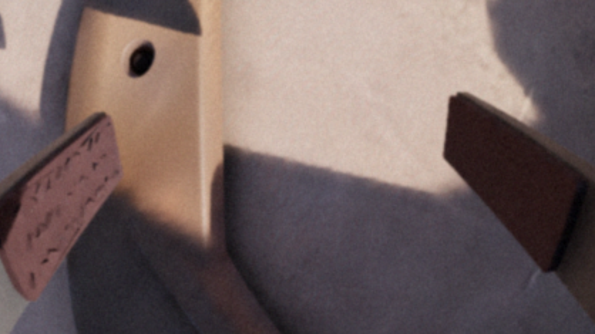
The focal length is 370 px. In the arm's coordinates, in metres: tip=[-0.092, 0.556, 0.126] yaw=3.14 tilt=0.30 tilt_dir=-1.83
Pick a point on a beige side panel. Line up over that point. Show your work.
Beige side panel: pixel (188, 300)
Where the gripper would land: (268, 123)
Offset right in the image ≈ -0.045 m
Offset up in the image ≈ -0.077 m
Image right, in the arm's axes = (cos(yaw), sin(yaw)) = (cos(3.14), sin(3.14)) = (-1.000, 0.002)
Image up, in the arm's axes = (-sin(yaw), cos(yaw)) = (-0.002, -1.000)
Move = offset right * image right + offset up * image up = -0.045 * (-1.000, 0.002) + (-0.077) * (-0.002, -1.000) = (0.045, 0.077) m
New position = tip + move = (-0.092, 0.556) + (0.045, 0.077) = (-0.047, 0.633) m
Distance to move = sqrt(0.045^2 + 0.077^2) = 0.089 m
Lined up before the move (within 0.02 m)? 0.089 >= 0.02, so no
